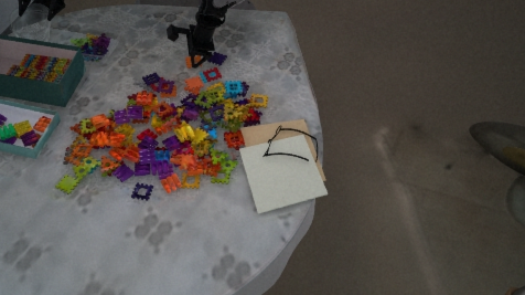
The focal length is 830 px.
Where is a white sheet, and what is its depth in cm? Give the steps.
Position in the image: (292, 183)
Opposite edges: (248, 181), (315, 162)
Size in pixels = sqrt((315 - 248)^2 + (181 - 162)^2) = 70 px
True size: about 18.6 cm
Distance from the camera = focal length * true size / size in pixels = 830 * 18.6 / 70 = 220.5 cm
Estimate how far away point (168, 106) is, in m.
2.309
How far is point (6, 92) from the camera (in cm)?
241.8
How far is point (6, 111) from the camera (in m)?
2.391
